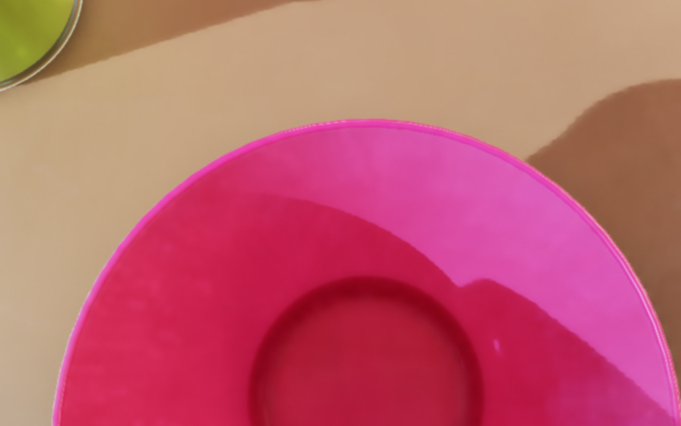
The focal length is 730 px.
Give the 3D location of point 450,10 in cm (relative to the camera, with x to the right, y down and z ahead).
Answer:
(2.9, -5.3, 18.8)

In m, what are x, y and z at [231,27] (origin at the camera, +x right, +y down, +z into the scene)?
(-0.028, -0.048, 0.189)

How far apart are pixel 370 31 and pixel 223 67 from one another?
3.9 cm

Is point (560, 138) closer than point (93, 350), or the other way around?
point (93, 350)

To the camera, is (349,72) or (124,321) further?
(349,72)

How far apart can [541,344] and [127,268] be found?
0.070 m

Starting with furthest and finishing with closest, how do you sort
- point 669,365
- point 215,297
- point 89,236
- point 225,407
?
point 89,236 > point 225,407 > point 215,297 > point 669,365

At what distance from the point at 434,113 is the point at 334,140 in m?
0.088

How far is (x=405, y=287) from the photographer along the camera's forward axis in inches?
6.66

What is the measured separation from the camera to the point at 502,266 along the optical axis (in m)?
0.123

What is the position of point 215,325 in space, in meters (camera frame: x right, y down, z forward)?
(-0.023, 0.020, 0.134)

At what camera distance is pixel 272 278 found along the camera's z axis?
14.4cm

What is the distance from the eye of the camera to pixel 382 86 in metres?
0.185

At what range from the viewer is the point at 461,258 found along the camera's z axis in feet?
0.438

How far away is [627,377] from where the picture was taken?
0.321 ft

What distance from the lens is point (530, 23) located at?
0.187 m

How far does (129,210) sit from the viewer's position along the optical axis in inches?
7.09

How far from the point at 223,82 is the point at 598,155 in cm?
9.6

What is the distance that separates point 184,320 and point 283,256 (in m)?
0.025

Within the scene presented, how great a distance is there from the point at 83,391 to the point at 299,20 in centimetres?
12.1

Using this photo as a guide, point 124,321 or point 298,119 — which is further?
point 298,119

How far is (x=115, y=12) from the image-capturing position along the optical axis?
191 mm

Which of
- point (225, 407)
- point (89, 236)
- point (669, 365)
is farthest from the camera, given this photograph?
point (89, 236)
